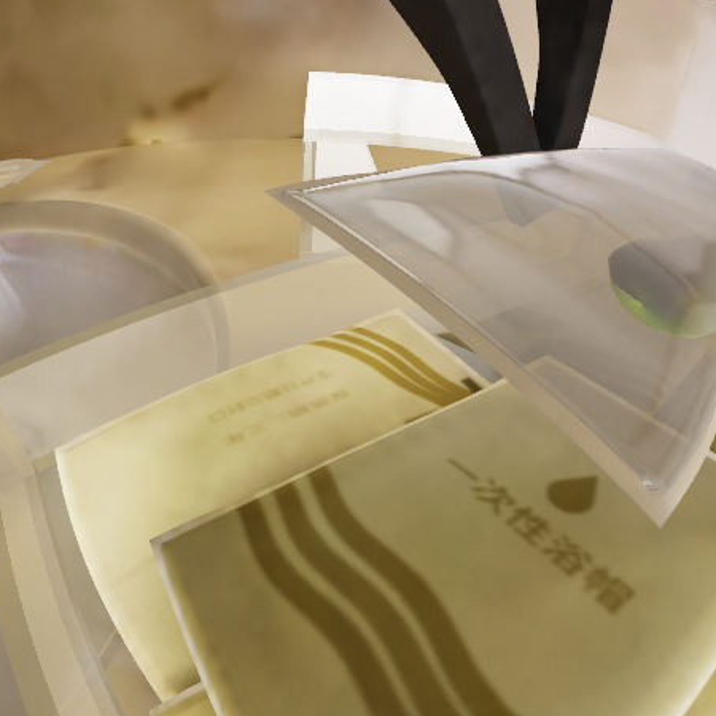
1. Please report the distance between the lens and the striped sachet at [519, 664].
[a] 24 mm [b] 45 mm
b
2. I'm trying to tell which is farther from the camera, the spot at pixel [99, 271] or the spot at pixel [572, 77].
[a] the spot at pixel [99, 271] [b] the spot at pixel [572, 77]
a
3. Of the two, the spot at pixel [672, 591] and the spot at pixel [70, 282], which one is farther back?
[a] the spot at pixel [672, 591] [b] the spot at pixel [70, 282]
b
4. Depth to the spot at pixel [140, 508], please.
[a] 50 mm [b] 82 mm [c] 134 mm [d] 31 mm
b
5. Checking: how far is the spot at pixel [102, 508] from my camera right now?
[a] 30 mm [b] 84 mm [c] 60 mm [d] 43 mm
b
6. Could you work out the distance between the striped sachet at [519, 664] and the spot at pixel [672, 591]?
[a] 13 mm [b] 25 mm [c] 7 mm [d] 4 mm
b
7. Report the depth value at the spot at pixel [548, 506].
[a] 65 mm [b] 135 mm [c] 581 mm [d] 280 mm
a
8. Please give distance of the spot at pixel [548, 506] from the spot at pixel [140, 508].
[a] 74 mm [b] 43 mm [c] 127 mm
a
